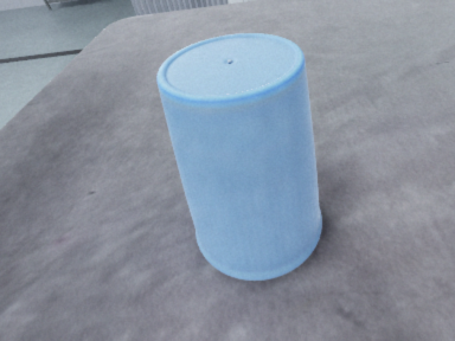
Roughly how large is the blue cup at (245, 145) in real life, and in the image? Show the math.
Physical size ≈ 12.3 cm
Endpoints: (224, 35), (272, 278)
Size in pixels = √((272 - 224)² + (278 - 35)²) = 248 px
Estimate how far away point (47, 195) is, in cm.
21.2
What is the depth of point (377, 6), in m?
0.45
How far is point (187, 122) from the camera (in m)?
0.09
